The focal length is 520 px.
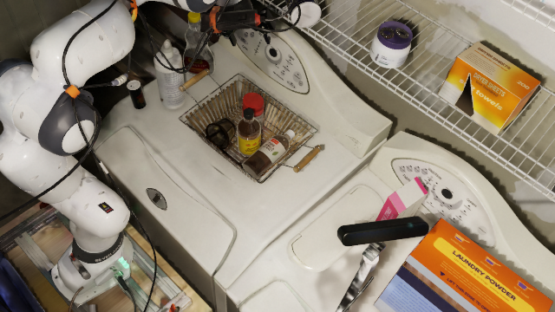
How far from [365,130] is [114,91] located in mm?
1750

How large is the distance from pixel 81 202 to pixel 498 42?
1.167 meters

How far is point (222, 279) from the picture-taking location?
142.9 cm

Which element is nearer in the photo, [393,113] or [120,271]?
[120,271]

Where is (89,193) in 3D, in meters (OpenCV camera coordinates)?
(-0.412, 0.083, 1.141)

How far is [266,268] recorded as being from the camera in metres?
1.389

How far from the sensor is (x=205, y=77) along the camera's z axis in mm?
1741

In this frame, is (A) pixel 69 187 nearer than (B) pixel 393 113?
Yes

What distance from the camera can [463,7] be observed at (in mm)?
1459

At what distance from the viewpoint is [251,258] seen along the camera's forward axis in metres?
1.419

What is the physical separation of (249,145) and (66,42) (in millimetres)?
711

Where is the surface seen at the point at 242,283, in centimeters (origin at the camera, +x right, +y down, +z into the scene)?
(-9.5, 34.5, 140.0)

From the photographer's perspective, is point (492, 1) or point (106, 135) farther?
point (106, 135)

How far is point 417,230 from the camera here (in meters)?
0.969

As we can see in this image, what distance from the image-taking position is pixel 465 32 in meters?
1.504

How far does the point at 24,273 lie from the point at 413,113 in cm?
134.8

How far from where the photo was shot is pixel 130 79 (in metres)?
2.888
